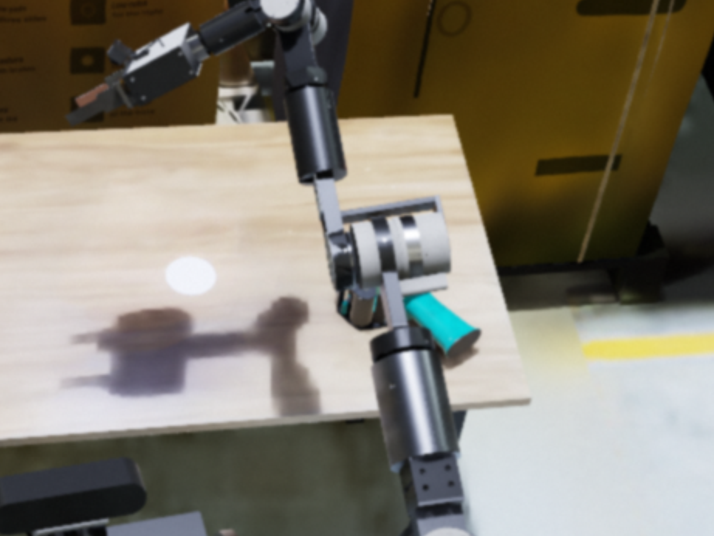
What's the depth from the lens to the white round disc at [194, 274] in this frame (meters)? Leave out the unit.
2.86
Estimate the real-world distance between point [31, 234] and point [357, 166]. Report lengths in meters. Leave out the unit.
0.54
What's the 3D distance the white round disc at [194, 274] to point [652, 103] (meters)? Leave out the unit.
1.07
